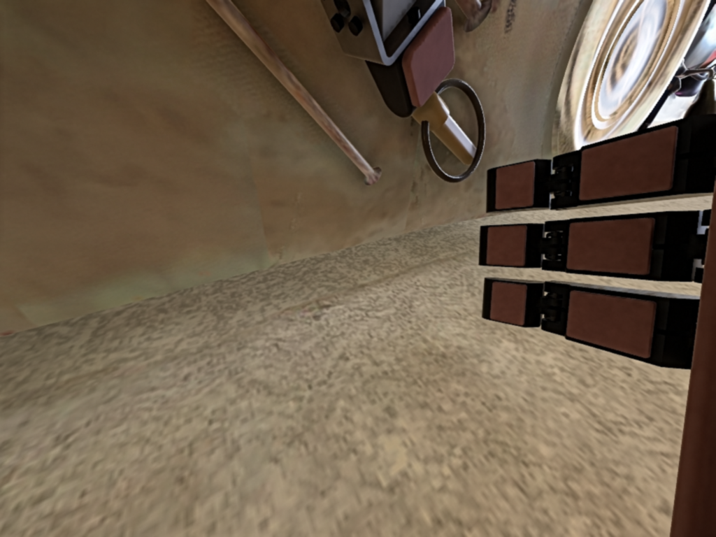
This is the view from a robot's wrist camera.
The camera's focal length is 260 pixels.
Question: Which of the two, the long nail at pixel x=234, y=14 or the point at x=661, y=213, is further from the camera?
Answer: point at x=661, y=213

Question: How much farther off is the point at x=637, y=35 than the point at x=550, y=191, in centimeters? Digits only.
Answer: 3.5

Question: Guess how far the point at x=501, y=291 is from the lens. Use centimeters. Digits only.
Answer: 15.3

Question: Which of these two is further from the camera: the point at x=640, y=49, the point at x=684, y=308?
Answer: point at x=640, y=49

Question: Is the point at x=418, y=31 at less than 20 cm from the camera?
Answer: Yes

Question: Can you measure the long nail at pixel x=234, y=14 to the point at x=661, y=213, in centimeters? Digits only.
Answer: 16.5

